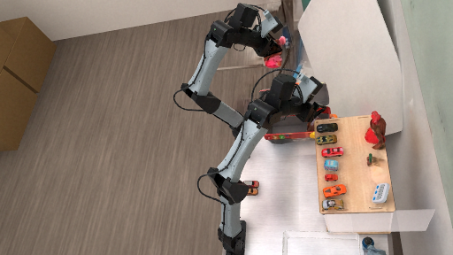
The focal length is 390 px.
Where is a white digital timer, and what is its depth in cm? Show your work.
Position in the image: (381, 193)
Edge pixels: (378, 203), (383, 183)
Apparent size = sqrt((383 - 378)^2 + (203 - 183)^2) = 21 px
Physical size: about 6.2 cm
Distance from the camera = focal length * physical size / apparent size = 390 * 6.2 / 21 = 115.1 cm
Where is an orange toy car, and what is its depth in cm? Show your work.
Position in the image: (339, 191)
Edge pixels: (323, 193), (345, 188)
Apparent size = sqrt((345 - 323)^2 + (193 - 188)^2) = 23 px
Physical size: about 6.8 cm
Distance from the camera = focal length * physical size / apparent size = 390 * 6.8 / 23 = 115.3 cm
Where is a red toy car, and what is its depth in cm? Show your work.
Position in the image: (333, 150)
Edge pixels: (321, 153), (343, 151)
Apparent size = sqrt((343 - 321)^2 + (153 - 151)^2) = 22 px
Physical size: about 6.8 cm
Distance from the camera = focal length * physical size / apparent size = 390 * 6.8 / 22 = 120.5 cm
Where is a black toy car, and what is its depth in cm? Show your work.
Position in the image: (333, 127)
Edge pixels: (316, 127), (337, 127)
Apparent size = 337 - 316 = 21 px
Physical size: about 6.8 cm
Distance from the camera = focal length * physical size / apparent size = 390 * 6.8 / 21 = 126.3 cm
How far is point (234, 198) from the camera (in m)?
1.143
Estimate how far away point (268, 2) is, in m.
3.012
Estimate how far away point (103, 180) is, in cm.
266.7
